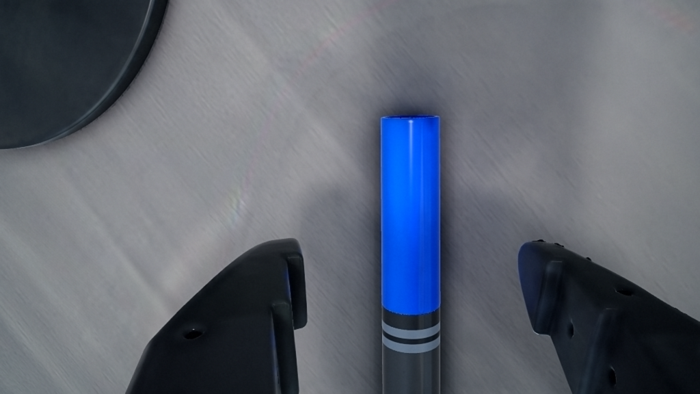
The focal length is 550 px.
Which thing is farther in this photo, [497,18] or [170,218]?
[170,218]

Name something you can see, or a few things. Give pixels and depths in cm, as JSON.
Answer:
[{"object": "blue capped marker", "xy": [422, 358], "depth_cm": 12.9}]

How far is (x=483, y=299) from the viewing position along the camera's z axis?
0.448ft

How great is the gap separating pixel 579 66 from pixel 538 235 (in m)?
0.040

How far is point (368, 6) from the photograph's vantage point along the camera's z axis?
0.129 metres

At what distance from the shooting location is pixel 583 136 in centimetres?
12.4

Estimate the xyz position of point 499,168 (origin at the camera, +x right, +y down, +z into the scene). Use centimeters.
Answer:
(3.5, -0.7, 12.9)

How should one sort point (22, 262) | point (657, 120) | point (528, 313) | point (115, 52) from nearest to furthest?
point (528, 313), point (657, 120), point (115, 52), point (22, 262)

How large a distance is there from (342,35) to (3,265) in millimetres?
130

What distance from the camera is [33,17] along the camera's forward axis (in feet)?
0.473

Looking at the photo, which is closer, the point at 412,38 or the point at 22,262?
the point at 412,38

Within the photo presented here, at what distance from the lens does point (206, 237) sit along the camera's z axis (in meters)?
0.153

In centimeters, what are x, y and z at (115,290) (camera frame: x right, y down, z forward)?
(-7.1, 2.8, 16.4)

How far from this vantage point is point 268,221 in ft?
0.482

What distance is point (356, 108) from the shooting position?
0.135m

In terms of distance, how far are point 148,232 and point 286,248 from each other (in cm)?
10.5

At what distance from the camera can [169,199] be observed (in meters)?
0.153

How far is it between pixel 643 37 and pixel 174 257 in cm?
13.0
